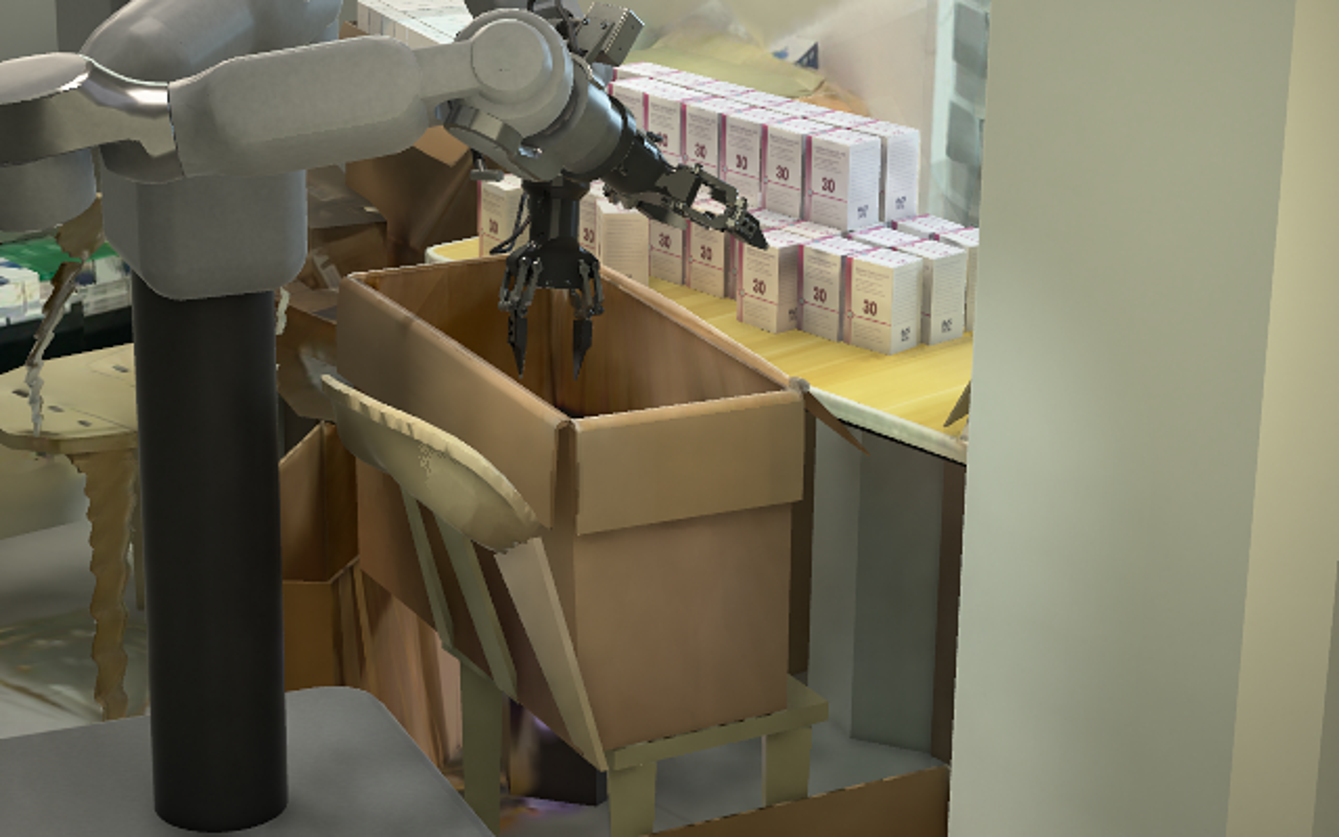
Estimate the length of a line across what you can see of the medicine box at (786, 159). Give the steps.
Actual size ≈ 10.5 cm
Edges: (771, 211), (799, 117)
Size in pixels = sqrt((799 - 771)^2 + (211 - 117)^2) = 98 px
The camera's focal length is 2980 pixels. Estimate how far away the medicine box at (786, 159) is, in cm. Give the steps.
Depth = focal length * actual size / size in pixels = 2980 * 10.5 / 98 = 319.3 cm
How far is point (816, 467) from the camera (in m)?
3.695
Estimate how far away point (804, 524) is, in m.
3.801
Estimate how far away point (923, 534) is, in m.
3.561
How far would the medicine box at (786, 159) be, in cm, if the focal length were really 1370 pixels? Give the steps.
Depth = focal length * actual size / size in pixels = 1370 * 10.5 / 98 = 146.8 cm
